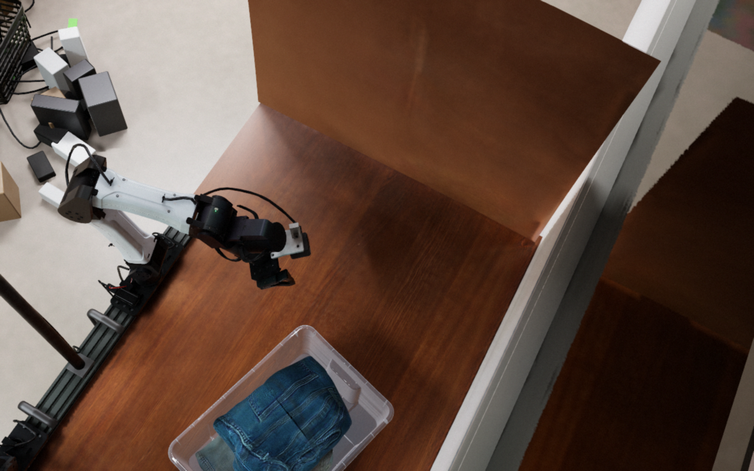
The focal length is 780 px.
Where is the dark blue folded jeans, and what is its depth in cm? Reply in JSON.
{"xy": [289, 431], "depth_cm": 159.0}
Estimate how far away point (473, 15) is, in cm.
138.3
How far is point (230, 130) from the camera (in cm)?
286.2
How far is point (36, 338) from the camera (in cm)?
247.5
